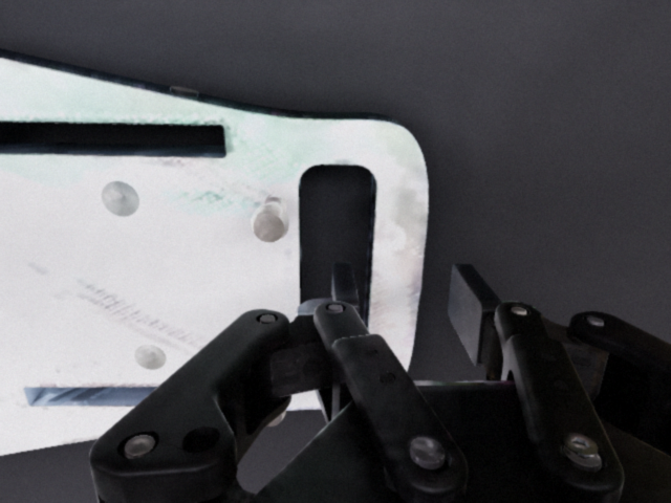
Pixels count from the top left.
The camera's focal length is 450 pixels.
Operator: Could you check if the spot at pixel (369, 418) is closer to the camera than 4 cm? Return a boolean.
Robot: false
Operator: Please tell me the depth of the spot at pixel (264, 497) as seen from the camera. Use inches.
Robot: Roughly 2.7 in from the viewpoint.
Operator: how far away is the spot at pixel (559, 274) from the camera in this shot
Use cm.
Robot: I'd say 20.1 cm.
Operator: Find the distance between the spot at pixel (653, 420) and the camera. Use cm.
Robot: Roughly 10.5 cm from the viewpoint.
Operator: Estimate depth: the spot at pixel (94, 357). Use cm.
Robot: Estimated at 18.8 cm.
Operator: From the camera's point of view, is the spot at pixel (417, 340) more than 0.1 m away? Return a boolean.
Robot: true
